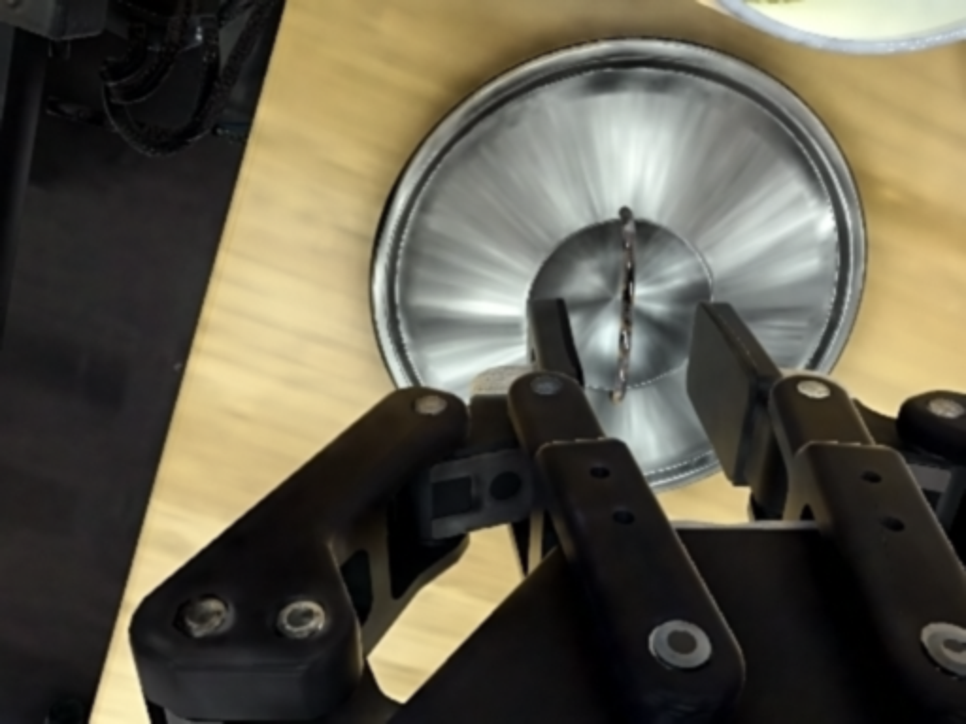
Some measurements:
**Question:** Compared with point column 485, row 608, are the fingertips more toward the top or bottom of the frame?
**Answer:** top

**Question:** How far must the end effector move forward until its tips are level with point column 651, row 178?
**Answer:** 2.5 centimeters

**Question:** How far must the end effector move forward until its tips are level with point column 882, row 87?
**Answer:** 3.3 centimeters

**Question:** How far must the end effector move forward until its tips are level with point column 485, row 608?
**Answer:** 3.4 centimeters

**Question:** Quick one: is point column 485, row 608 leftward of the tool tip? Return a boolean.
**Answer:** true

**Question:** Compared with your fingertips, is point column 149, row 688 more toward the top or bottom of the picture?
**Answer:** bottom

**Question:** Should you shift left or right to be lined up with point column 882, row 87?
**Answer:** right

